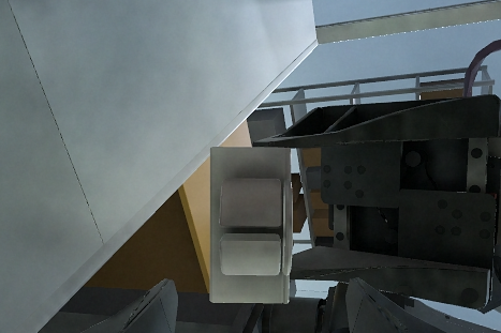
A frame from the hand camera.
**Ignoring left-right and up-down, how far ahead of the fingers along the tool axis is point [114, 246]? Tell me briefly.**
Still 10.0 centimetres.

**Left or right: which way must the jaws travel to line up with point [114, 246]? Answer in a sentence.**
I'd say left.

**aim check on the light grey clip located at [239, 255], tolerance 3.2 centimetres
(yes/no)**
yes

